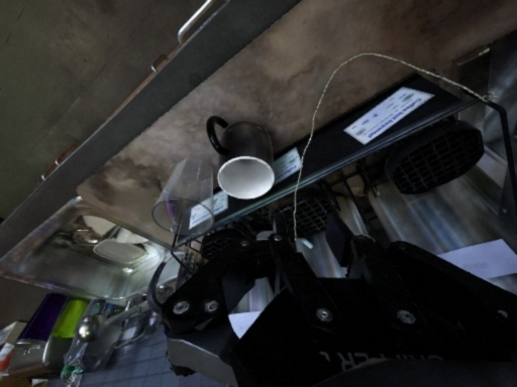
Q1. How far does the drip tray grid at column 440, row 163 sit to either side of the jaws?
A1. Right 20.8 cm.

Q2. Hey, is the surface at column 457, row 182 within 50 cm of your fingertips right now? Answer yes or no.
A2. Yes.

Q3. Along the line the hand is pointing, how far ahead of the fingertips does the drip tray grid at column 440, row 163 lie?
A3. 14.5 cm.

Q4. How far laterally do the gripper fingers have to travel to be aligned with the clear plastic container at column 173, row 215?
A4. Left 18.6 cm.

Q5. closer to the fingers: the surface at column 417, row 72 or the black mug
A5. The black mug.

Q6. Should the hand be moved left or right to match up with the surface at column 235, row 70?
A6. Left.

Q7. In the picture from the camera on the wrist, what's the up/down difference between the drip tray grid at column 440, row 163 and the gripper's direction line?
A7. Up 2.4 cm.

